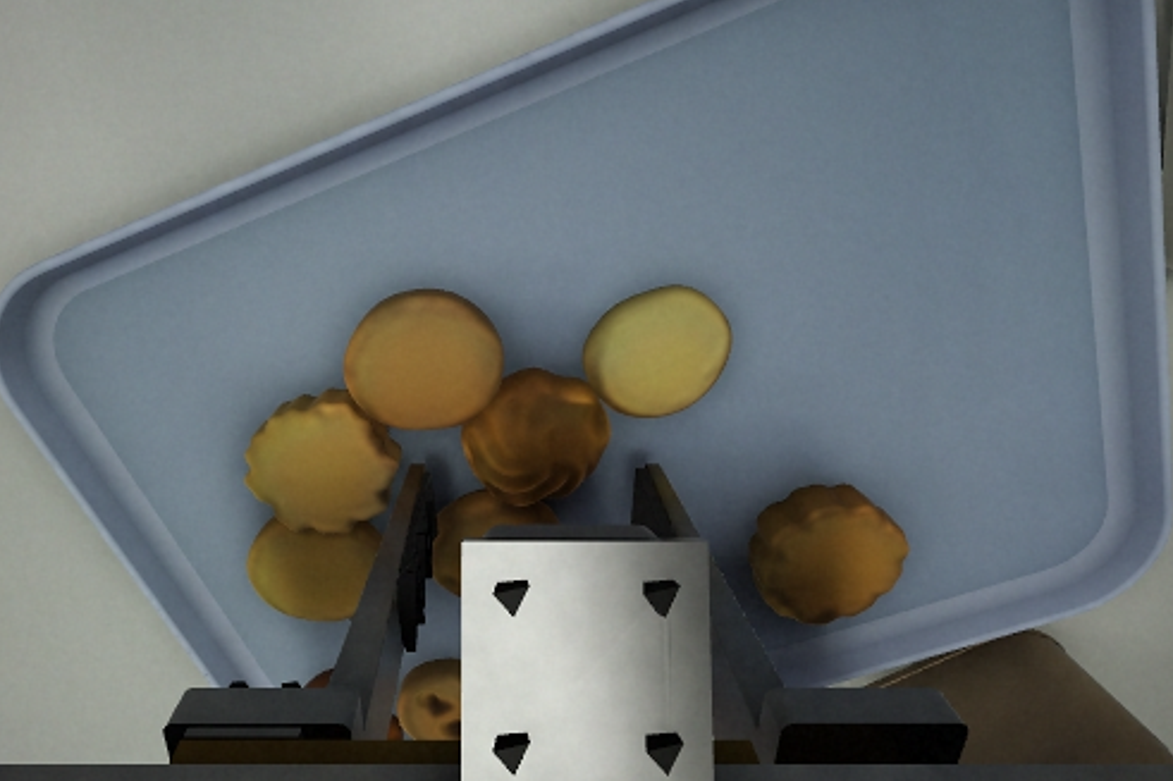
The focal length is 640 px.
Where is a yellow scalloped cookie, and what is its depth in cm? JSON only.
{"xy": [345, 452], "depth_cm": 18.0}
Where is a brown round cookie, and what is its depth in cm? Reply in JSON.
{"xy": [433, 357], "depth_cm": 17.3}
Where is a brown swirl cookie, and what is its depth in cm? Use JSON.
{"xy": [538, 459], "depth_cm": 18.1}
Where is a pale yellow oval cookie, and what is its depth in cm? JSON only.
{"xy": [624, 369], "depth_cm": 17.9}
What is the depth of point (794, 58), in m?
0.16
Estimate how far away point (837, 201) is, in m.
0.17
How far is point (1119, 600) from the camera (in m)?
0.22
